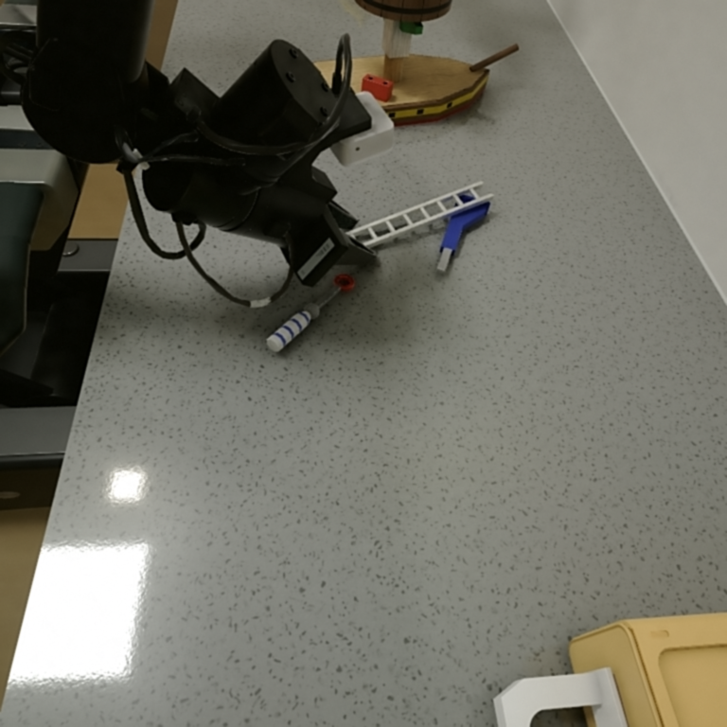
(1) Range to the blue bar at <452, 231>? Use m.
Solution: 0.518 metres
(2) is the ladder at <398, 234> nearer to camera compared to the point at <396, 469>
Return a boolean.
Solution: false
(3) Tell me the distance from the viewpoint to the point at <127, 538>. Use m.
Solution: 0.343 metres
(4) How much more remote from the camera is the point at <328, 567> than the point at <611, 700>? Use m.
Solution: 0.075 metres
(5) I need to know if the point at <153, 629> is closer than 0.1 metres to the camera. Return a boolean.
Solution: false
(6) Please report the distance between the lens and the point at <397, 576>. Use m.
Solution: 0.344 metres
